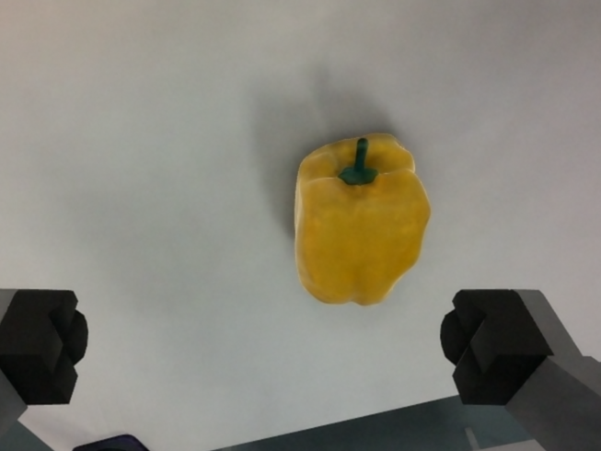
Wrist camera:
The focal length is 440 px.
Seen from the wrist camera, the yellow bell pepper is offset from the fingertips by 5.8 cm right.
To be level with the yellow bell pepper, the gripper must still advance 10.8 cm.
Ignoring sideways offset, the point at (249,255) is ahead of the fingertips along the gripper's axis by 15.8 cm.
Measured at the fingertips, my distance to the point at (364,327) is 26.3 cm.
The point at (551,32) lies roughly 22.9 cm from the fingertips.
